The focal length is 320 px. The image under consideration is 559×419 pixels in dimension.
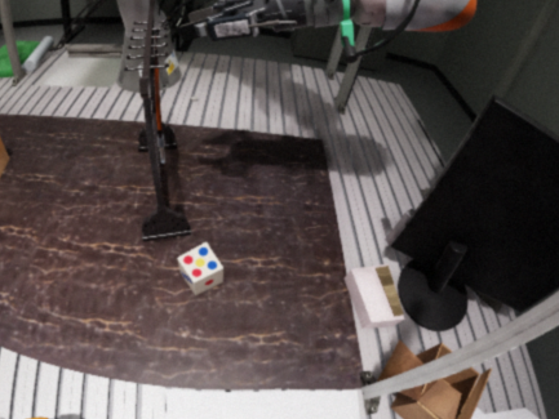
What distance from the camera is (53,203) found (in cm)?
55.2

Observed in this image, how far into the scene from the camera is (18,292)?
429 millimetres

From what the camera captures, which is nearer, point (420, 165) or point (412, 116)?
point (420, 165)

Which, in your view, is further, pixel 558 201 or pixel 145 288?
pixel 145 288

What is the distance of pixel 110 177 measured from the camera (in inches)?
24.52

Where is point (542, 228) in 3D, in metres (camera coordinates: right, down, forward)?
(0.411, 0.045, 0.381)

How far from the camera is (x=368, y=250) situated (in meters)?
0.63

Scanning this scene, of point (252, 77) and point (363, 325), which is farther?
point (252, 77)

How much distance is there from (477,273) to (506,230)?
12.7 cm

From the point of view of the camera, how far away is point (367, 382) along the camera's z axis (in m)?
0.44

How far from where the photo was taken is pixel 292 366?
0.47 m

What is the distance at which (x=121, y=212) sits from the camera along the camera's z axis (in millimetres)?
580

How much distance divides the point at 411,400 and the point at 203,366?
315 mm

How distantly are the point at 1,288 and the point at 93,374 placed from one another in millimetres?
244

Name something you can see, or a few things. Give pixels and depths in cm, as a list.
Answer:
- black screen (491,240): 44.9 cm
- white carton (365,286): 53.3 cm
- black rack (159,226): 53.0 cm
- white cube (198,264): 48.8 cm

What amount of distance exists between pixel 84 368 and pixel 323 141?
2.428 feet

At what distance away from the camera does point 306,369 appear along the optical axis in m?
0.47

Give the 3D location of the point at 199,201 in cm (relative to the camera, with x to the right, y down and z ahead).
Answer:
(-16.2, -1.4, 63.2)
